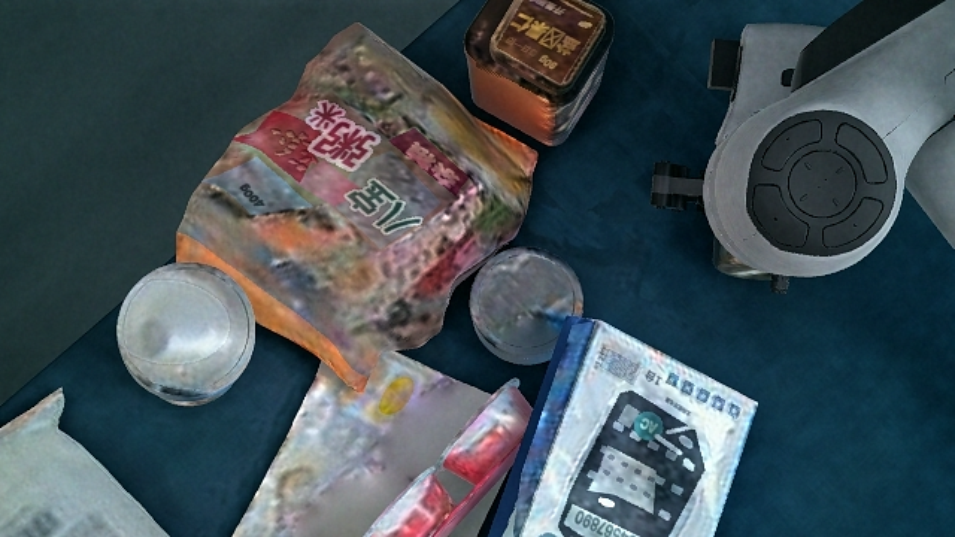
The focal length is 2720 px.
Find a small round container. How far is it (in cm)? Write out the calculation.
Location: (503, 293)
Edges: (489, 349), (557, 256)
Apparent size = √((557 − 489)² + (349 − 256)²) = 115 px
Real size ≈ 6.7 cm
Distance from the camera = focal length × real size / apparent size = 2720 × 6.7 / 115 = 158.5 cm
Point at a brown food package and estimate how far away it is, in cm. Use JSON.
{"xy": [542, 70], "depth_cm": 152.6}
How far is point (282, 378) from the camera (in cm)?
160.1
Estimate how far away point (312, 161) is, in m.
1.575
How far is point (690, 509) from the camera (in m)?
1.540
